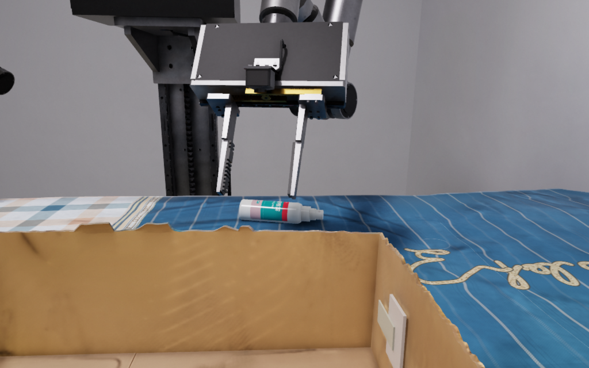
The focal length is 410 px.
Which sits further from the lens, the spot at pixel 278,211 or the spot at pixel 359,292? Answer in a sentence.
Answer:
I think the spot at pixel 278,211.
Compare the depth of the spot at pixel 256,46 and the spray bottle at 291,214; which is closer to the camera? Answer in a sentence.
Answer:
The spot at pixel 256,46 is closer to the camera.
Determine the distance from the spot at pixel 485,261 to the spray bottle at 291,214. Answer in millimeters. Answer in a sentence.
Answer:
It's about 282 mm.
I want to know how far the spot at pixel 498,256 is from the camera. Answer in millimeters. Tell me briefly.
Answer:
Around 542 mm.
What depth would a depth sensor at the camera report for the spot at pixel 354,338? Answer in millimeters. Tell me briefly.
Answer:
Roughly 345 mm.
